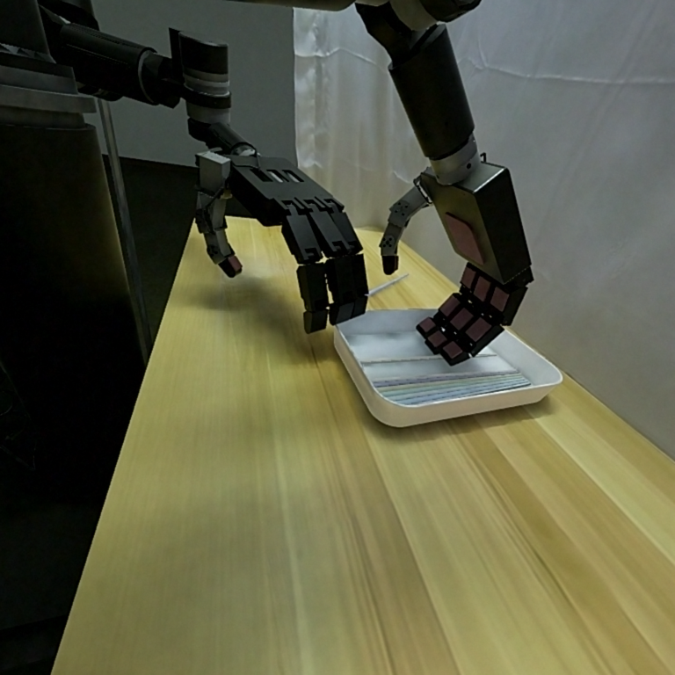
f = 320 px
1. Distance of the light blue chopstick seen at 440,395 relative to pixel 144,666? (Unit: millimeters) Leave out the unit.
343
2. Give me the range from the camera to the pale yellow chopstick seen at 385,389. (Unit: millimeters) Leave out the unit.
393
3. What is the distance between the camera and pixel 86,666? (Unit: millimeters) Leave out the unit.
175
4. between pixel 482,293 and pixel 277,500 which is further from camera
pixel 482,293
5. how about the light blue chopstick seen at 440,395, is it farther than 500 millimetres from the camera
Reply YES or NO.
NO.
6. Say whether pixel 473,340 is located less than 700 millimetres from the camera that shot this. Reply YES or NO.
YES.
7. Along the optical axis, what's the offset from pixel 144,666 to pixel 446,373? (Unit: millimeters) Leave out the unit.
276
8. Tell me the distance between the camera and pixel 337,489. (Unit: millimeters) Leave out the unit.
286
